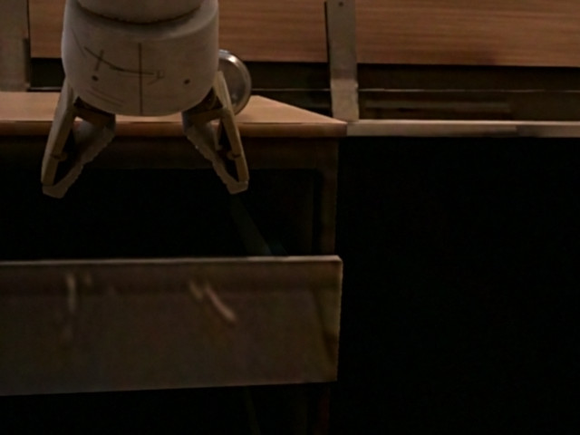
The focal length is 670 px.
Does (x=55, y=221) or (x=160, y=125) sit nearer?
(x=160, y=125)

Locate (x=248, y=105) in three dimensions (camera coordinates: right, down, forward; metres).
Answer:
(-0.056, -0.153, 0.919)

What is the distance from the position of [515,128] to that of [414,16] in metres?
0.307

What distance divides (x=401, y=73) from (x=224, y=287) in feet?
2.990

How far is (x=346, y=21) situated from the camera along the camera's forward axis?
1258mm

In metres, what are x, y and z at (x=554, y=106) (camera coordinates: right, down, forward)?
(0.591, -0.248, 1.506)

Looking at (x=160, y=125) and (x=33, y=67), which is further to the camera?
(x=33, y=67)

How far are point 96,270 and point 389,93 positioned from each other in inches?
37.37

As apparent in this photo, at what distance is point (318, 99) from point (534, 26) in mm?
489

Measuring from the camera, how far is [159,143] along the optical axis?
631 millimetres

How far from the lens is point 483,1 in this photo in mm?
1404

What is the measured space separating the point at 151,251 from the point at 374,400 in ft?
2.344

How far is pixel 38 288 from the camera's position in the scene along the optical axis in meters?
0.620

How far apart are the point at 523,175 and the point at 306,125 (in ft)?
2.897

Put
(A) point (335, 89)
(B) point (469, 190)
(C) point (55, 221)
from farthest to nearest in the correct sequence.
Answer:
1. (B) point (469, 190)
2. (A) point (335, 89)
3. (C) point (55, 221)

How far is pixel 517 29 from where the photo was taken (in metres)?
1.430

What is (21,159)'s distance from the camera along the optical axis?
2.009ft

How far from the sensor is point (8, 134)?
59.7 centimetres

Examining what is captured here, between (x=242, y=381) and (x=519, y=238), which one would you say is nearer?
(x=242, y=381)

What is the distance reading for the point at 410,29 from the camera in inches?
54.69

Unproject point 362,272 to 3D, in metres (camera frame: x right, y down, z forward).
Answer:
(0.149, 0.112, 1.377)

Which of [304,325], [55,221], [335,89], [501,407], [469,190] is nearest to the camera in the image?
[304,325]

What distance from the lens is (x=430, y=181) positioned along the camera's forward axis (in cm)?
136.0
